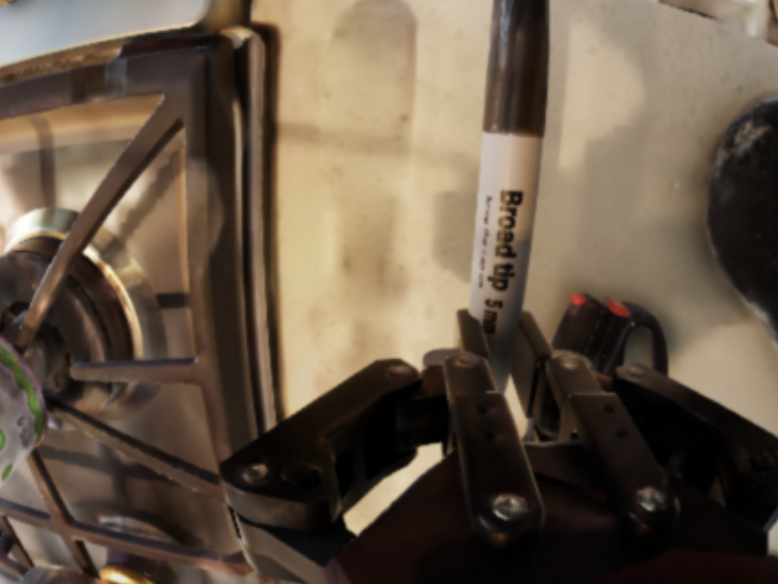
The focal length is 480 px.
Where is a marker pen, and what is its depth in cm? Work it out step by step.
Location: (492, 264)
Edges: (473, 261), (529, 266)
Span in the image = sqrt((529 - 473)**2 + (266 - 261)**2) = 56 px
Actual span ~ 1.8 cm
Distance = focal length * actual span / span in the image = 480 * 1.8 / 56 = 15.4 cm
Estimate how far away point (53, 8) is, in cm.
12.9
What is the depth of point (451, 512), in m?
0.079
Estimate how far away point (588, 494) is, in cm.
8.2
